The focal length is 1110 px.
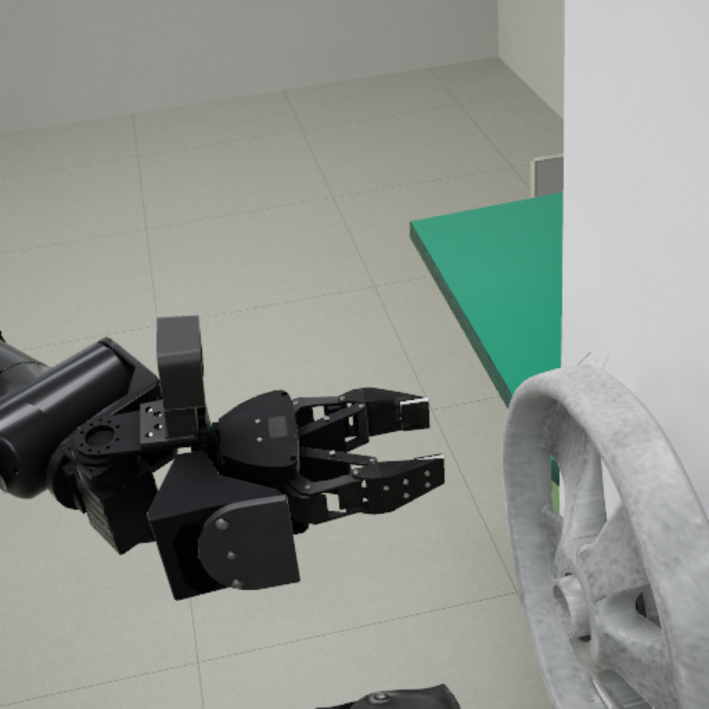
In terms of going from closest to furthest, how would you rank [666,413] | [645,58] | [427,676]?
[645,58]
[666,413]
[427,676]

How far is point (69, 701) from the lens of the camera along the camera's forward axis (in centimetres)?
194.3

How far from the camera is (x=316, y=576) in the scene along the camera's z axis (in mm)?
2146

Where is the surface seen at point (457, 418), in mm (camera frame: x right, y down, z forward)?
(235, 147, 2527)

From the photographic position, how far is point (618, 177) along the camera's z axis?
77.6cm

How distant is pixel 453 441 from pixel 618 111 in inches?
68.72

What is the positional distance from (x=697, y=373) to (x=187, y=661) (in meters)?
1.490

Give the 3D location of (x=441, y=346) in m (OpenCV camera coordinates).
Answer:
(0.217, -0.019, 2.780)

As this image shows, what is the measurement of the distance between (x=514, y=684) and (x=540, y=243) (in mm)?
839

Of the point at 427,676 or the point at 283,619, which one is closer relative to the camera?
the point at 427,676

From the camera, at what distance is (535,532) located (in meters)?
0.813

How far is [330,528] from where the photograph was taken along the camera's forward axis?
2258 mm

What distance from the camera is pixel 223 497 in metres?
0.702

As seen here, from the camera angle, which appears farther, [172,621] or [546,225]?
[172,621]

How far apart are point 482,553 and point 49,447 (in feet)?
4.864

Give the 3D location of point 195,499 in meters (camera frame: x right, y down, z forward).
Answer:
(-0.101, 0.092, 0.702)

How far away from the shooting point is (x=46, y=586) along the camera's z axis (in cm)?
218.6

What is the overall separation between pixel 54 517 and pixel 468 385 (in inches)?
38.91

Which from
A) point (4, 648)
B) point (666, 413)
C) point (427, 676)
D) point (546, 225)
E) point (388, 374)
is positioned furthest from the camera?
point (388, 374)

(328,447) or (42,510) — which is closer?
(328,447)

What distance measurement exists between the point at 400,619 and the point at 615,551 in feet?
4.764

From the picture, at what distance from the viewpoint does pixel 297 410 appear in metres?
0.801

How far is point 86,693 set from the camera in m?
1.955
